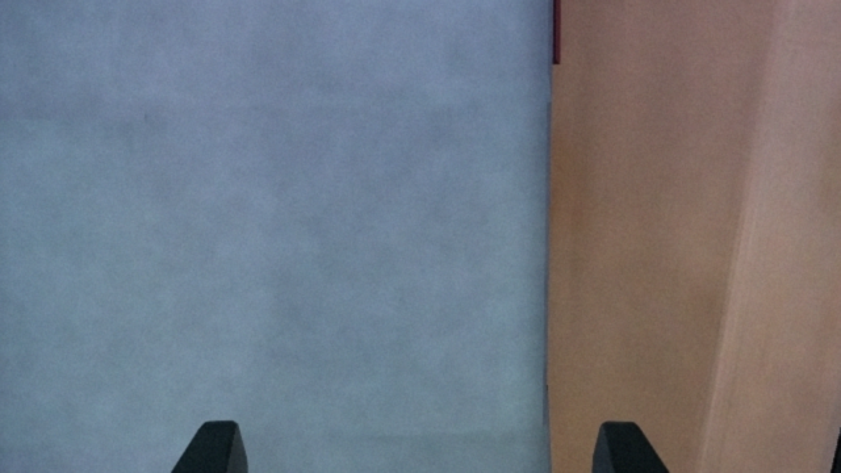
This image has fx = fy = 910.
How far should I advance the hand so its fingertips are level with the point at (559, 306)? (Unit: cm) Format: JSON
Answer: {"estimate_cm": 12.5}
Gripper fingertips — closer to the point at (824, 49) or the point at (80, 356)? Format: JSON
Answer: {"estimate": "point at (80, 356)"}
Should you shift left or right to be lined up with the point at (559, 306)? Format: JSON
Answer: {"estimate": "right"}
